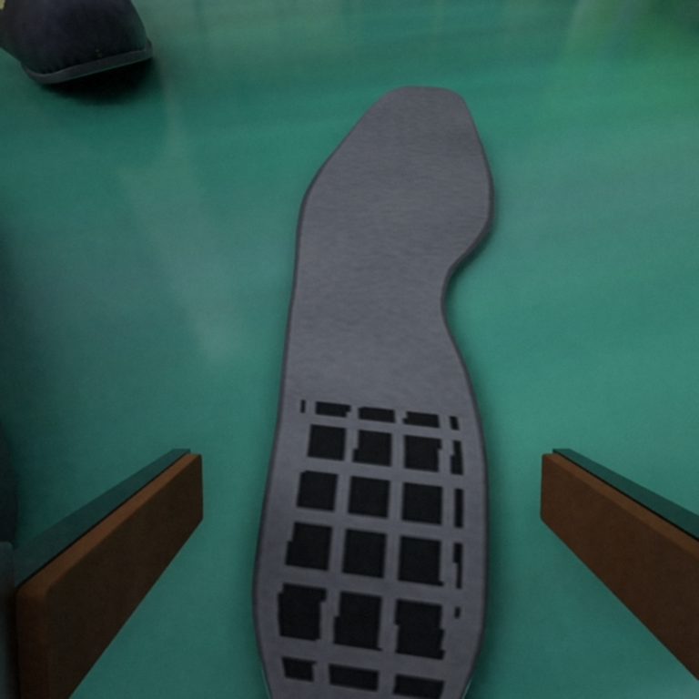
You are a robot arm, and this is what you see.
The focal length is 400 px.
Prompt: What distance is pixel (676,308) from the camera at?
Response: The distance from the camera to pixel (676,308) is 6.3 inches.

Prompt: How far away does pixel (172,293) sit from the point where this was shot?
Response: Pixel (172,293) is at a depth of 6.5 inches.

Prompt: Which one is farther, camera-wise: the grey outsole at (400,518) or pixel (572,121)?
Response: For the grey outsole at (400,518) versus pixel (572,121), the deeper object is pixel (572,121).

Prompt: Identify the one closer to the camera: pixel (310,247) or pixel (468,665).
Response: Comparing pixel (310,247) with pixel (468,665), the nearer to the camera is pixel (468,665).

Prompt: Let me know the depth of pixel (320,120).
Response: The z-distance from the camera to pixel (320,120) is 9.8 inches.

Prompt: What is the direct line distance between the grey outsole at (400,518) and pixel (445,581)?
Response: The actual distance between the grey outsole at (400,518) and pixel (445,581) is close to 0.7 inches.

